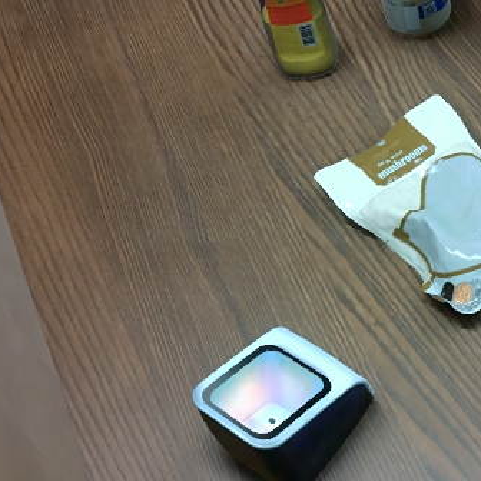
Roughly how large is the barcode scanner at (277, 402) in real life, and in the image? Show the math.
Real size ≈ 11.1 cm
Endpoints: (224, 364), (340, 447)
Size in pixels = √((340 − 224)² + (447 − 364)²) = 143 px
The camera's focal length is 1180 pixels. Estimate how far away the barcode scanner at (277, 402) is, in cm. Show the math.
Depth = focal length × real size / size in pixels = 1180 × 11.1 / 143 = 91.6 cm
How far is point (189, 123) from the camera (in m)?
1.165
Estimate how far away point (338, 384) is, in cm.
90.2
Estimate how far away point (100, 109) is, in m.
1.198
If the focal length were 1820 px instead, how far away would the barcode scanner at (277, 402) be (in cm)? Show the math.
Depth = focal length × real size / size in pixels = 1820 × 11.1 / 143 = 141.3 cm
